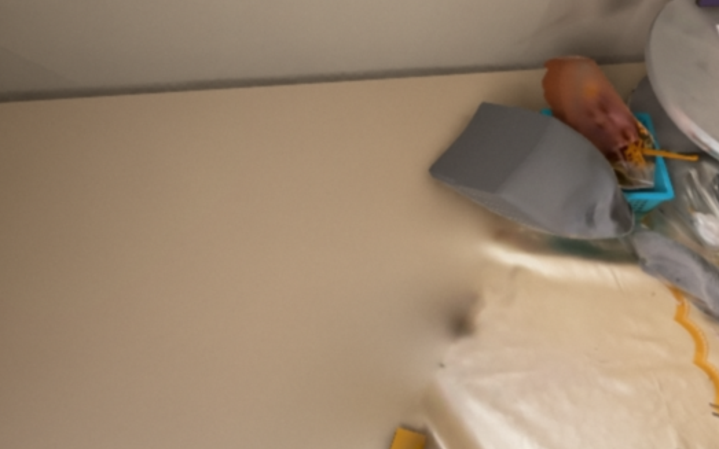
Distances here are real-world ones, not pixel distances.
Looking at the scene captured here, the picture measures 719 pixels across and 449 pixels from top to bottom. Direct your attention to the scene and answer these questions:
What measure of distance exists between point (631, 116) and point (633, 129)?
0.02 metres

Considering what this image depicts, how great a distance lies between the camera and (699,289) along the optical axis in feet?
3.65

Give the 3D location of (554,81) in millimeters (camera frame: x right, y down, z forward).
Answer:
(268, -196, 1166)

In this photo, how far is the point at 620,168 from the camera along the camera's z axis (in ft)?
3.70

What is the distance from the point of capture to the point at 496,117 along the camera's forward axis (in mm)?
1161

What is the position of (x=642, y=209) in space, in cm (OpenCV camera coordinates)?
(38.7, -2.1, 115.7)

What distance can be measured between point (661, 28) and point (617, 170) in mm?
218

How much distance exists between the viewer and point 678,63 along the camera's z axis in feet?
3.74

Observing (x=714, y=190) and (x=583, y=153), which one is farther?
(x=714, y=190)

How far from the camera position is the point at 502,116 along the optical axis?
1.16 metres

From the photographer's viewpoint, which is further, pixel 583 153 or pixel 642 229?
pixel 642 229

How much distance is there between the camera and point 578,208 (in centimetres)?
107.2

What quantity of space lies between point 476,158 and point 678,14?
1.206ft

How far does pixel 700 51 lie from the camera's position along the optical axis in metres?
1.16

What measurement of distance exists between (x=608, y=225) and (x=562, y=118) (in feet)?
0.53

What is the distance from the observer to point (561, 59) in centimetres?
119.0
